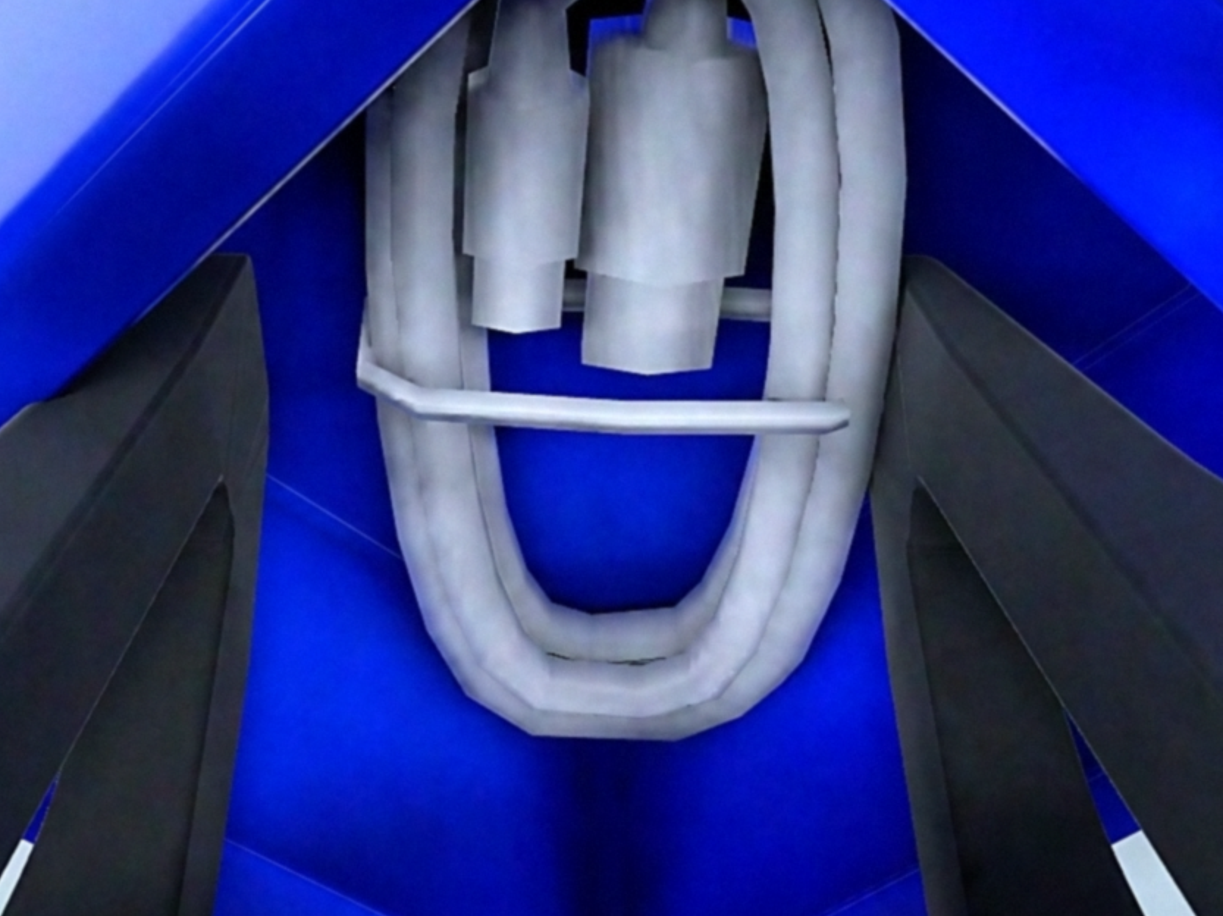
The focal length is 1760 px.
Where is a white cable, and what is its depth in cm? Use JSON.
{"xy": [602, 194], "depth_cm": 10.4}
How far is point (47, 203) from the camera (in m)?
0.08
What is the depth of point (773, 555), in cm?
11.8
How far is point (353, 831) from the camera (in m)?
0.12
